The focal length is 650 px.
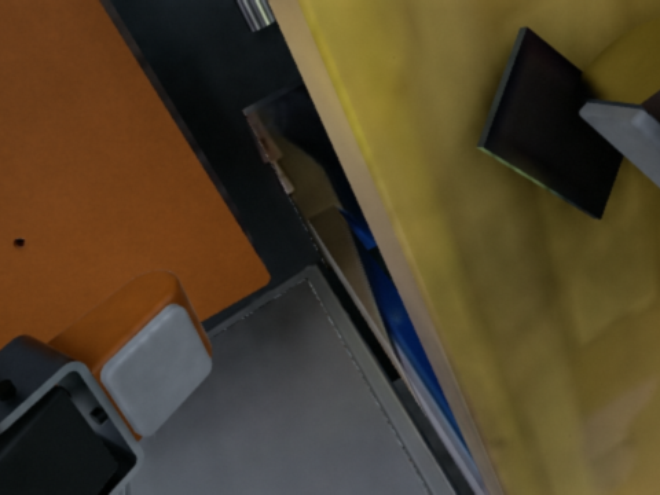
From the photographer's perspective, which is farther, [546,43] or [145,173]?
[145,173]

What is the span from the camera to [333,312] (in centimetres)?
105.1

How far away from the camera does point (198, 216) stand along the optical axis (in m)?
0.672

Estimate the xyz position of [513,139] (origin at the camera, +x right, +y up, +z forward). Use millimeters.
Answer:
(33, 20, 120)

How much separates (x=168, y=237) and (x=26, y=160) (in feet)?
0.514

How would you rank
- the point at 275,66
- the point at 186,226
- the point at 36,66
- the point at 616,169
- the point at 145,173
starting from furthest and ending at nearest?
the point at 275,66 → the point at 186,226 → the point at 145,173 → the point at 36,66 → the point at 616,169

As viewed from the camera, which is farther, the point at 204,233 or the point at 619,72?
the point at 204,233

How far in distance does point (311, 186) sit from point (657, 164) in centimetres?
94.0

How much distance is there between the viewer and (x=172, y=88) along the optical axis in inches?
35.60

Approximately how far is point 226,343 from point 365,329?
0.305 meters

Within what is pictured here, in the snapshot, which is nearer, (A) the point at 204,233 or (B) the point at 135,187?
(B) the point at 135,187

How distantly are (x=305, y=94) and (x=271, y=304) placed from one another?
1.226 ft

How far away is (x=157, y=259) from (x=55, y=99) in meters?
0.195

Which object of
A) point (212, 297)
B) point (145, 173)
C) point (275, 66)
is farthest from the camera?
point (275, 66)

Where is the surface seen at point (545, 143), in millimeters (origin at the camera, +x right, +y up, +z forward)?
(40, 20, 124)

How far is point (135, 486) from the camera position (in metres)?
0.974

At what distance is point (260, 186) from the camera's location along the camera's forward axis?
103.6 centimetres

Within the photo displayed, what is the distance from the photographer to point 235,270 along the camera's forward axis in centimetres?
72.4

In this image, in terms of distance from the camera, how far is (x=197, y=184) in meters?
0.652

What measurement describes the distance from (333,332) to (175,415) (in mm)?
290

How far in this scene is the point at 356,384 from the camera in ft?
3.061

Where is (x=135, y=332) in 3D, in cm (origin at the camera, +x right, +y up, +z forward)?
(-4.2, -1.8, 14.0)

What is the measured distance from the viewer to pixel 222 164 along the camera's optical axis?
39.06 inches
